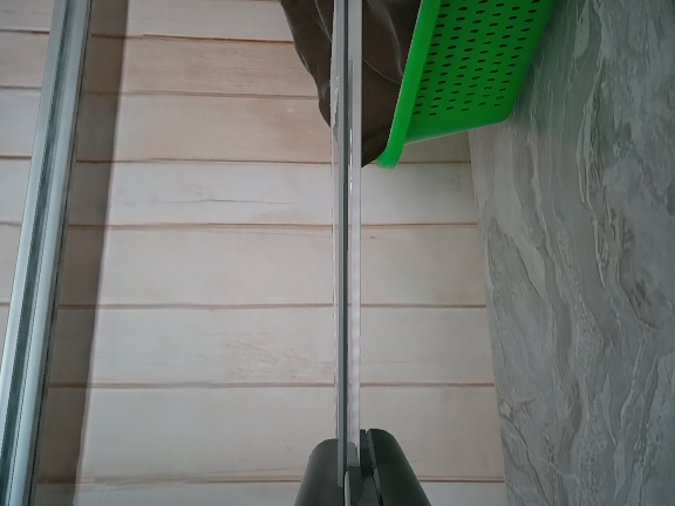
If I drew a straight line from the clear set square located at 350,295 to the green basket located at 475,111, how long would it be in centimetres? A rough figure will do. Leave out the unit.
47
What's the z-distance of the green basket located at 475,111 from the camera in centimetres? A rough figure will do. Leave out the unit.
53
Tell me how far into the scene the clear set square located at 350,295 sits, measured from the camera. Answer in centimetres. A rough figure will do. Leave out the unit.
8
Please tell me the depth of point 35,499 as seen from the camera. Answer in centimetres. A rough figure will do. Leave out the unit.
55
